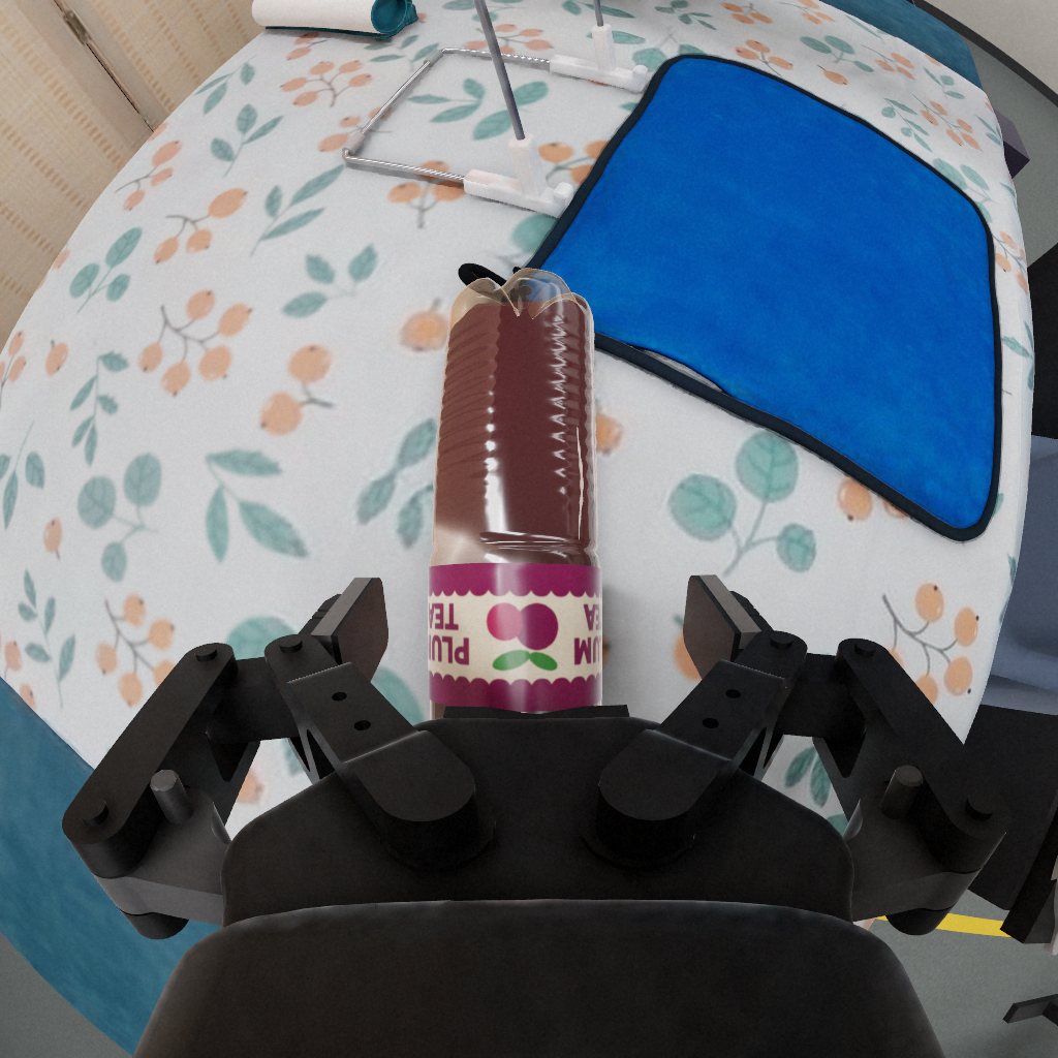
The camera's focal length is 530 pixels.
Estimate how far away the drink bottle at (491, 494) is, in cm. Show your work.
Actual span: about 5.7 cm
Opposite edges: (433, 494), (596, 494)
Span in pixels = 596 - 433 = 163 px
Depth = focal length * actual span / span in pixels = 530 * 5.7 / 163 = 18.5 cm
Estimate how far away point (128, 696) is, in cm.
22.0
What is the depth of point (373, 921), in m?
0.024
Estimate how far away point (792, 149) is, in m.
0.259
